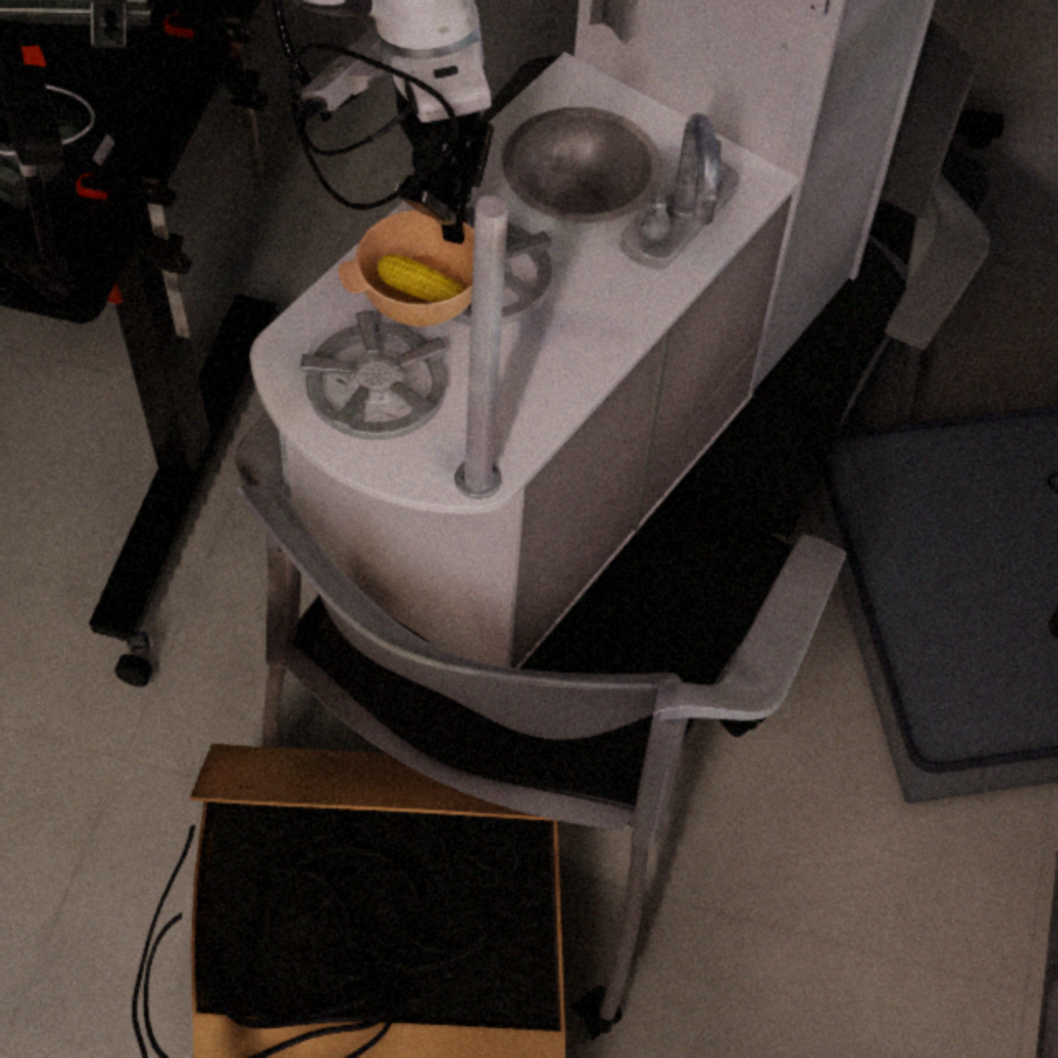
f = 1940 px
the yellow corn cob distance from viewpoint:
1.79 m
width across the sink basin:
0.17 m
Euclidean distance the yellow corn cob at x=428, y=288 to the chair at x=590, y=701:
0.44 m
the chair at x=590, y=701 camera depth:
1.93 m
